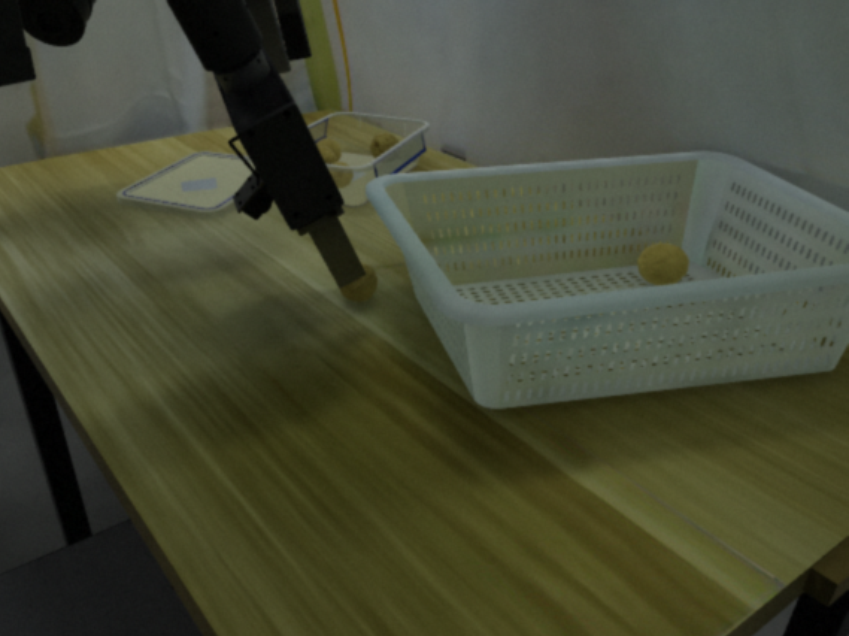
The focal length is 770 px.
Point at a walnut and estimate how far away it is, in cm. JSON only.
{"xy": [652, 260], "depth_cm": 69.2}
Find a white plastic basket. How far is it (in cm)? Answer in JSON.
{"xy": [502, 326], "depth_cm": 49.6}
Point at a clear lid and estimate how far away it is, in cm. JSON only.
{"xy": [205, 182], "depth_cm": 95.1}
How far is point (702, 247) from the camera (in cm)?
74.5
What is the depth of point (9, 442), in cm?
172.7
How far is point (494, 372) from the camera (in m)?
0.53
